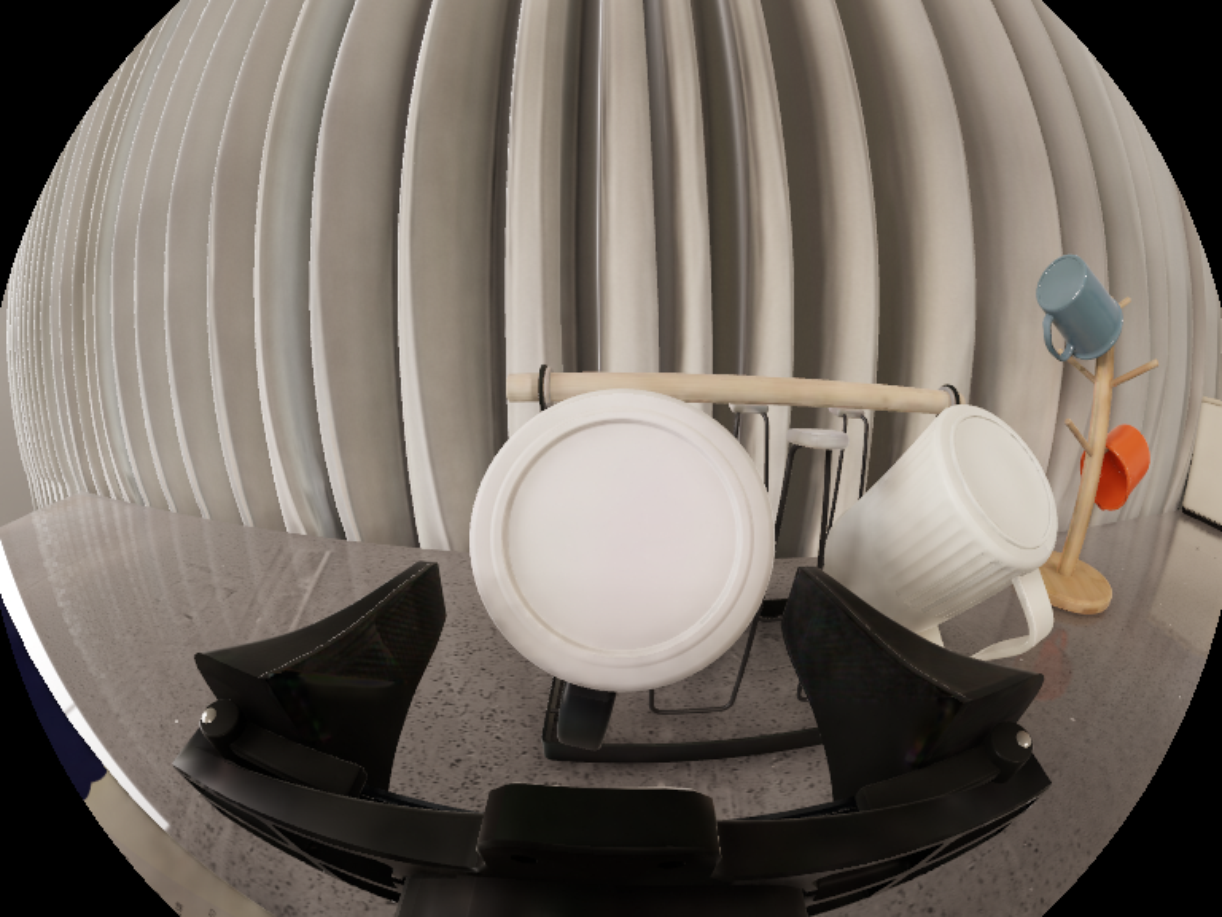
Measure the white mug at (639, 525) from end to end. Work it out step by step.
Physical size ≈ 8.3 cm
Endpoints: (501, 631), (743, 448)
Apparent size = sqrt((743 - 501)^2 + (631 - 448)^2) = 303 px
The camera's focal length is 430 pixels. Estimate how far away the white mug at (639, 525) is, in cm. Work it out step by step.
Depth = focal length * physical size / apparent size = 430 * 8.3 / 303 = 11.8 cm
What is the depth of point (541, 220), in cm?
30.8
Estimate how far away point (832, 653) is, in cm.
8.4
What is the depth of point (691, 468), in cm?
11.7
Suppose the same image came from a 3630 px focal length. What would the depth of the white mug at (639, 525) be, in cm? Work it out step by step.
Depth = focal length * physical size / apparent size = 3630 * 8.3 / 303 = 99.4 cm
